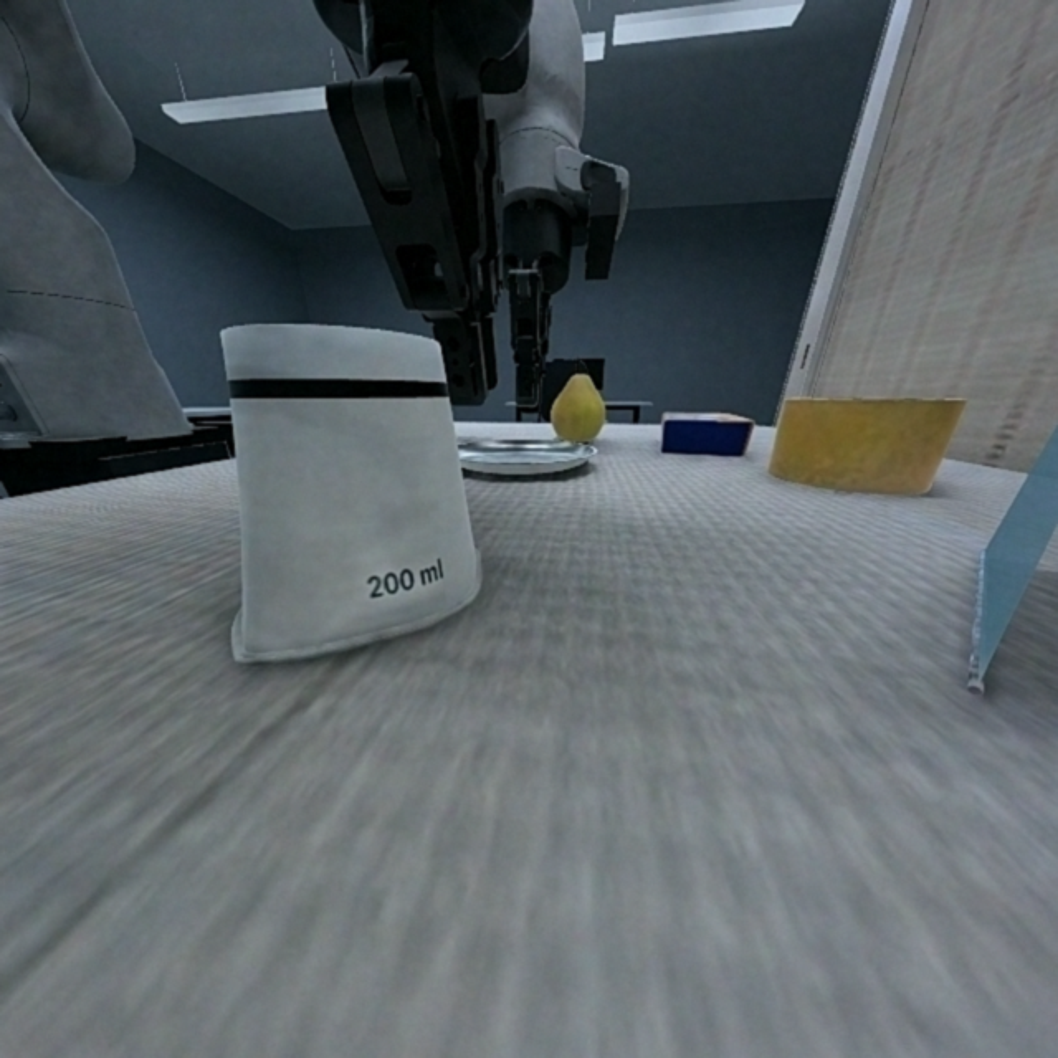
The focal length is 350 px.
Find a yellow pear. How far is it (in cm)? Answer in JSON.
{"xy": [567, 417], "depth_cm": 43.8}
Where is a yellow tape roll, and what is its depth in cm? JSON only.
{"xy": [835, 433], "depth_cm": 22.4}
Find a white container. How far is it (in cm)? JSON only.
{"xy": [328, 452], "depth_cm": 7.6}
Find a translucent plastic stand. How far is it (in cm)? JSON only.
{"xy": [1040, 543], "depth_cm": 7.0}
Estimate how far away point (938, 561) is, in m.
0.133
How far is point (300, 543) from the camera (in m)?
0.080
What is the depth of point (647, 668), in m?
0.082
